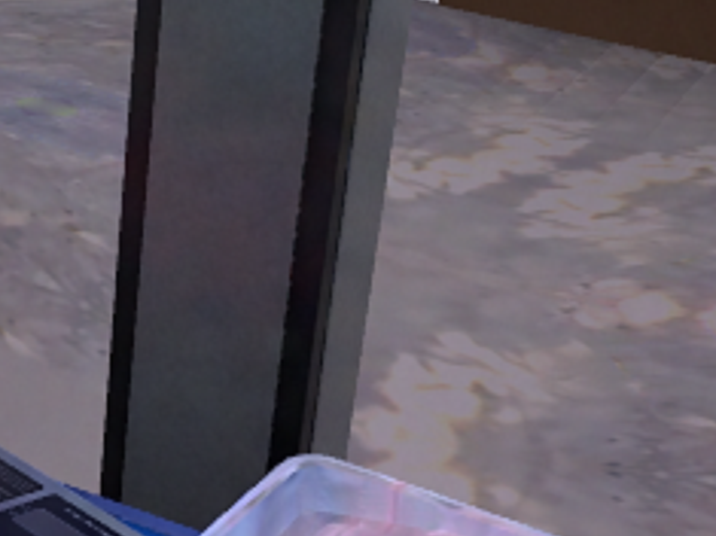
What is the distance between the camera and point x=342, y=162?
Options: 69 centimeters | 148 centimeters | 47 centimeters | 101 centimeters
101 centimeters
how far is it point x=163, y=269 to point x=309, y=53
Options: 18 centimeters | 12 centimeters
18 centimeters
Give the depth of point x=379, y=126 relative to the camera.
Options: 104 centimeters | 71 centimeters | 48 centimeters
104 centimeters
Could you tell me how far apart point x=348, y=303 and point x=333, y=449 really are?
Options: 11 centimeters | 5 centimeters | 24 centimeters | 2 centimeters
11 centimeters
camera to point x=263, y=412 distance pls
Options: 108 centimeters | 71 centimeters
108 centimeters
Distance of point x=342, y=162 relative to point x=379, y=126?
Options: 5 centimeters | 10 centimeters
5 centimeters
